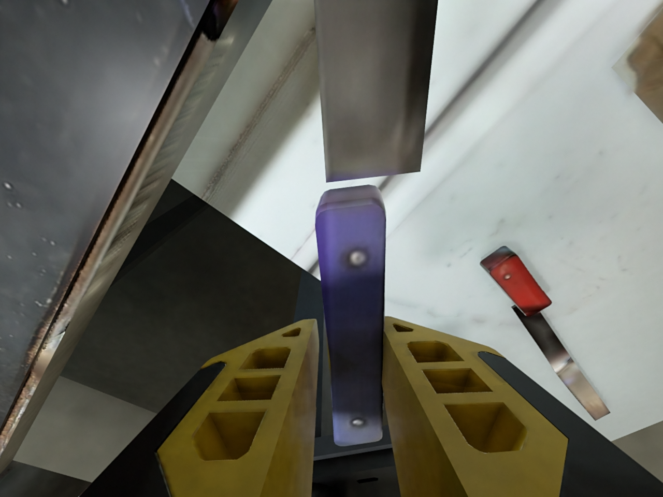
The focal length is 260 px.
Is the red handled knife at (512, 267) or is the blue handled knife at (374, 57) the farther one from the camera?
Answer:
red handled knife
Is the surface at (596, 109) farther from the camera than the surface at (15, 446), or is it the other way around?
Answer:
surface at (15, 446)
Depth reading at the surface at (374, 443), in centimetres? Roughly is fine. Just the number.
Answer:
18
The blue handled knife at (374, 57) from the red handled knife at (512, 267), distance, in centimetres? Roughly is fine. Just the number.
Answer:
23
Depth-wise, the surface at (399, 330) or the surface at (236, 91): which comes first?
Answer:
surface at (399, 330)
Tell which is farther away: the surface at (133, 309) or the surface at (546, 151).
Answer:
surface at (133, 309)
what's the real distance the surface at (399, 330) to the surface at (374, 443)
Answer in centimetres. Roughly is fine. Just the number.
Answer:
14
